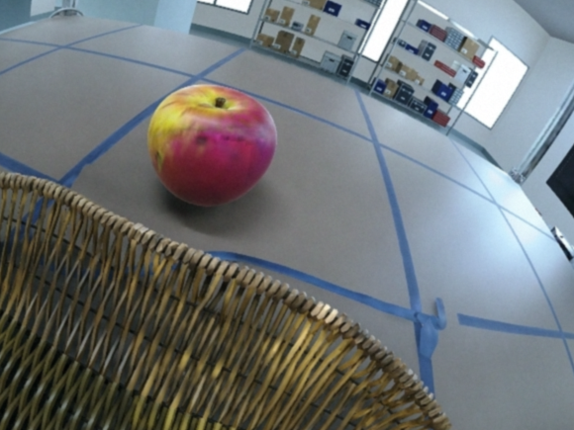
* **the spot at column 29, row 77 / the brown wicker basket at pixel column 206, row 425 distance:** 369 millimeters
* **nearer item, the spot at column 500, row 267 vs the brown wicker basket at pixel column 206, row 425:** the brown wicker basket at pixel column 206, row 425
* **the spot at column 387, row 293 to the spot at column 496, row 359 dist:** 107 millimeters
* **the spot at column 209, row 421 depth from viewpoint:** 86 millimeters
